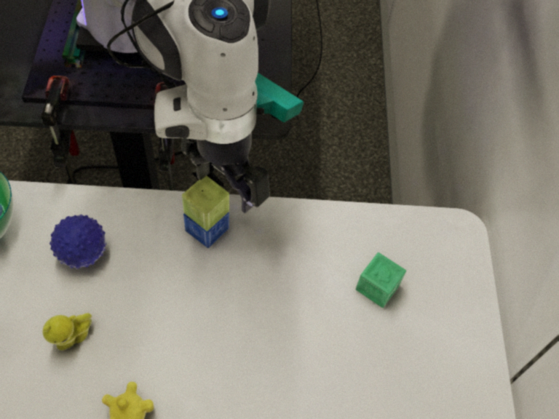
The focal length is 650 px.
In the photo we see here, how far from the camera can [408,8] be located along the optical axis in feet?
6.50

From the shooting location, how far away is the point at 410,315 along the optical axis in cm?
105.4

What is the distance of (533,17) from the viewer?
101.2cm

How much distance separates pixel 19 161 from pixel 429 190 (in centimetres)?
119.6

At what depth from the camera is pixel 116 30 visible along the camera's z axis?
1.09m

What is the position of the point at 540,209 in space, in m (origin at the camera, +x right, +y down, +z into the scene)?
(0.377, -0.001, 0.943)

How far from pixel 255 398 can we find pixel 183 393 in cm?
10.6

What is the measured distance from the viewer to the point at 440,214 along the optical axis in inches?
45.80

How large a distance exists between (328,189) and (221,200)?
3.147 feet

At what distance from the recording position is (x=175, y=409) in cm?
95.1

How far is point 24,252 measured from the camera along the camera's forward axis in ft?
3.52

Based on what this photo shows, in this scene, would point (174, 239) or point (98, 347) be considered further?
point (174, 239)

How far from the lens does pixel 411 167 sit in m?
1.80

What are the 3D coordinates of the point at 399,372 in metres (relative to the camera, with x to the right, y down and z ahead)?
(0.185, 0.249, 1.001)

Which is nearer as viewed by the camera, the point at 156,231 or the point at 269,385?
the point at 269,385

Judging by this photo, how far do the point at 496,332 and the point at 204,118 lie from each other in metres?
0.59

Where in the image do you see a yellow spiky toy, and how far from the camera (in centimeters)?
(126, 406), 89.0 centimeters

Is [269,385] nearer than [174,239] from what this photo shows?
Yes

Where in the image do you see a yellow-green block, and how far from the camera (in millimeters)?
[196, 201], 1022 millimeters

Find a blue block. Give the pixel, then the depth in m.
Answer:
[220, 227], 1.087 m

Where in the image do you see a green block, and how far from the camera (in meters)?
[370,283], 1.024 meters

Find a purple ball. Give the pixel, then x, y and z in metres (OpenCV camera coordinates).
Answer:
[78, 246], at (-0.308, 0.056, 1.002)
